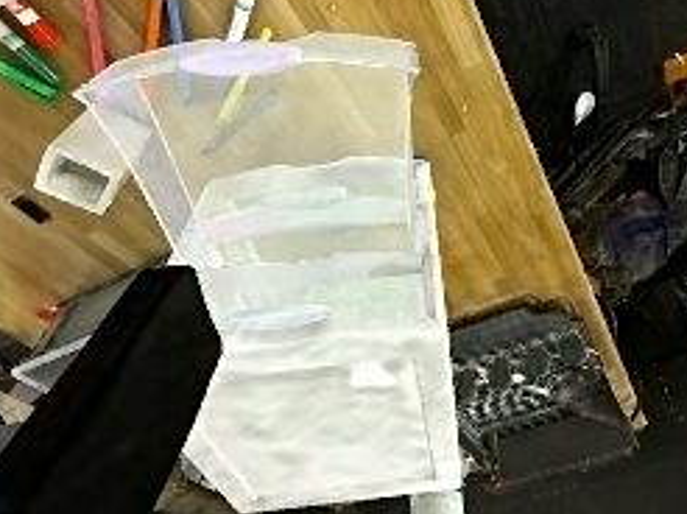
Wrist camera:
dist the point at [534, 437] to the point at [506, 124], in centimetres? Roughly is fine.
71
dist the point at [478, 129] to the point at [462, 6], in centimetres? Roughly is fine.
16
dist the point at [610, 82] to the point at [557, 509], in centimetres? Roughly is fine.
118
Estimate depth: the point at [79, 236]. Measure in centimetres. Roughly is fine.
77
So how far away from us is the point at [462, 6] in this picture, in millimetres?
467
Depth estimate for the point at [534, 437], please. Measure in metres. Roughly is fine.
0.97
